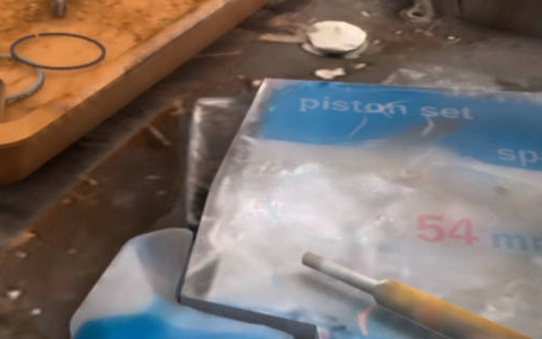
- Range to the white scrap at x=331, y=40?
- 0.603 metres
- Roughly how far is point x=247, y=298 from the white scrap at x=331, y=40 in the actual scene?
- 0.243 metres
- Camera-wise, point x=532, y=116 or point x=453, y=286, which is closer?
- Point x=453, y=286
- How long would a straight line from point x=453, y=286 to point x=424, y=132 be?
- 0.118 metres
